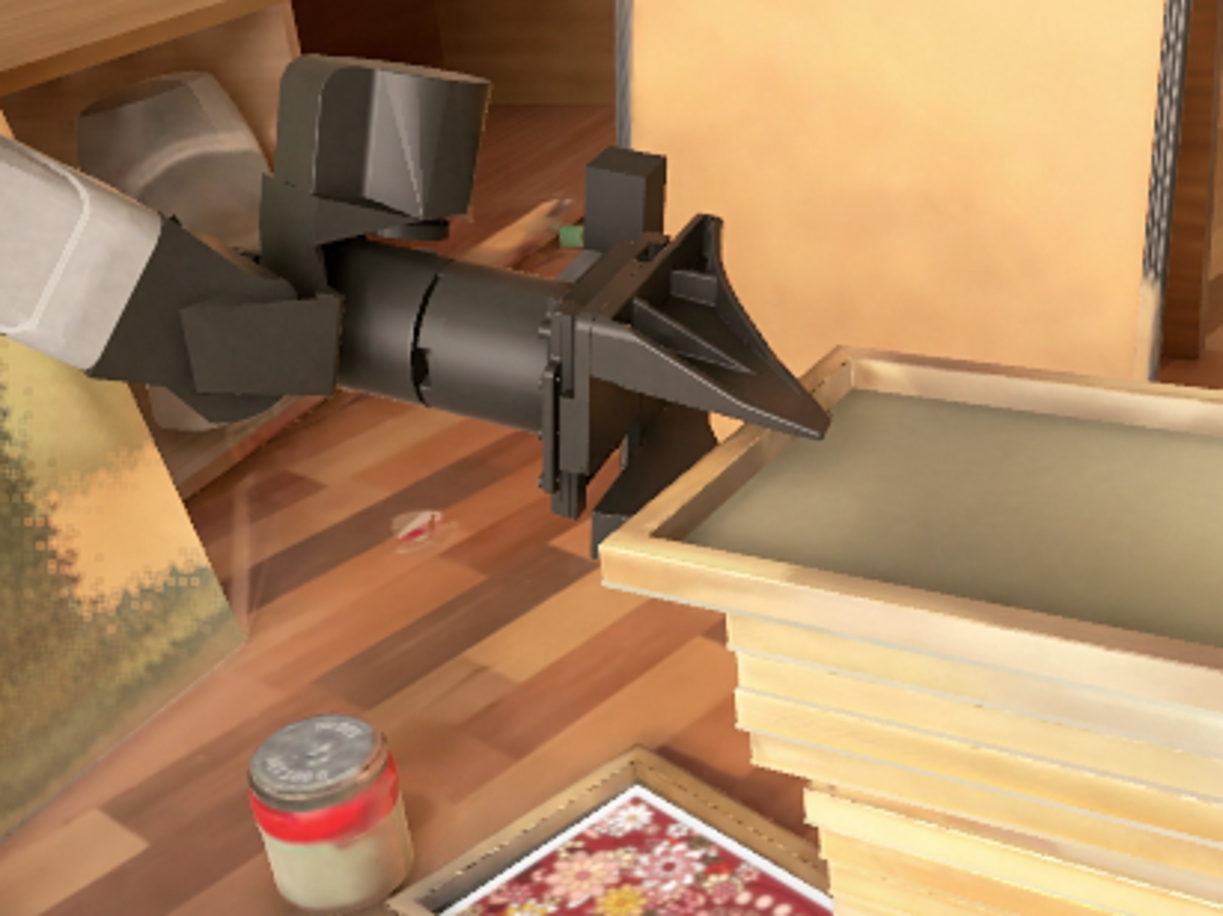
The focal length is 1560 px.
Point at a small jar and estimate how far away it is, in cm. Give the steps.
Pixel: (319, 887)
Edge pixels: (276, 881), (410, 841)
Span in pixels = √((410 - 276)² + (881 - 841)²) = 140 px
True span ≈ 6.6 cm
Distance from the camera = focal length · true span / span in pixels = 1560 · 6.6 / 140 = 73.5 cm
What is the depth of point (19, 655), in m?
0.86
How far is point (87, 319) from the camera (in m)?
0.49
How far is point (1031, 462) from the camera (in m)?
0.50
